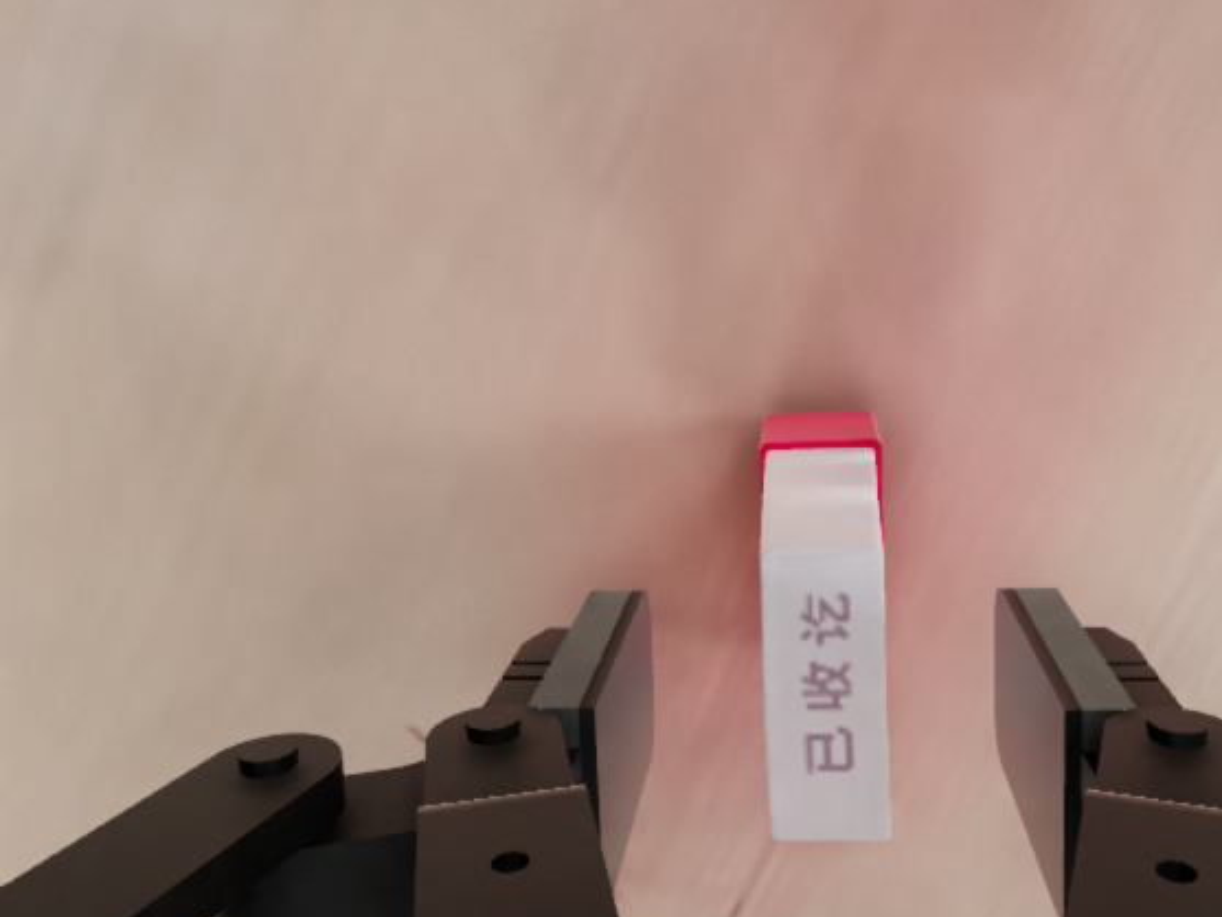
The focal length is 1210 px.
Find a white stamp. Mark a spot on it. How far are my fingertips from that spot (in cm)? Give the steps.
Where the fingertips would meet: at (822, 680), depth ≈ 14.7 cm
White stamp: at (815, 733), depth ≈ 13.3 cm
Ahead = object depth - fingertip depth = 13.3 - 14.7 = -1.4 cm
Right of the fingertips ≈ -0.2 cm
Down from the fingertips ≈ 0.2 cm
Total distance = sqrt(ahead^2 + right^2 + down^2) = sqrt((-1.4)^2 + (-0.2)^2 + 0.2^2) = 1.4 cm
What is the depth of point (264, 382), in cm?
20.1
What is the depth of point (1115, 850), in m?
0.078
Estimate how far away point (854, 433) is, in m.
0.177
